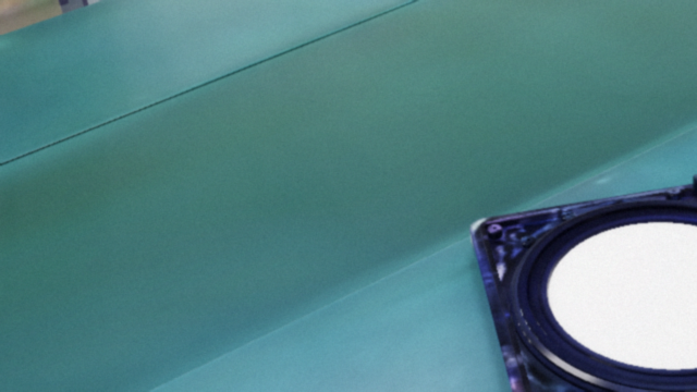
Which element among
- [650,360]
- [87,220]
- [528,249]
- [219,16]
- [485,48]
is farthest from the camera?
[219,16]

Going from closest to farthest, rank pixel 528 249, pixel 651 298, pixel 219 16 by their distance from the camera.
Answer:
pixel 651 298 → pixel 528 249 → pixel 219 16

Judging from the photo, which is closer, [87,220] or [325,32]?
[87,220]

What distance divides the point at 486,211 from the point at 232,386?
285mm

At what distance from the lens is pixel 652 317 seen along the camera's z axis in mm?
733

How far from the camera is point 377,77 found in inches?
45.99

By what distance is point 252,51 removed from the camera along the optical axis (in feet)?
4.165

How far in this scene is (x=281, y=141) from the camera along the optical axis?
3.568 ft

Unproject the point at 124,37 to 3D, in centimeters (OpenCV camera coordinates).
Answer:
(-29.6, -21.0, 136.7)

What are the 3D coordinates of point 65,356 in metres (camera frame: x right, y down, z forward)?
(-0.234, 0.133, 0.856)

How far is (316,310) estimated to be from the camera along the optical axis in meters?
0.849

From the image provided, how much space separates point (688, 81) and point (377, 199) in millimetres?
353

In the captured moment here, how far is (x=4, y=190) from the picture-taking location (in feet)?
3.597

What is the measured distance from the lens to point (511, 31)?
3.969 ft

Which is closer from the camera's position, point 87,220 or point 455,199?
point 455,199

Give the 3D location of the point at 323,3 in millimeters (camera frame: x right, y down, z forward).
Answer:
(-32, -252, 1353)

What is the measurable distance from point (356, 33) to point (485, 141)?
1.030 feet

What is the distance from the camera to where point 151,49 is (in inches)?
52.05

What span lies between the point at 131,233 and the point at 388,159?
0.854 ft

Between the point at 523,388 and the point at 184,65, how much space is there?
2.339 feet

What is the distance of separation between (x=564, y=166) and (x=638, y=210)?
0.144 m

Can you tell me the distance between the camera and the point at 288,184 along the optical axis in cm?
101.7

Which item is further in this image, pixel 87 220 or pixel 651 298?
pixel 87 220
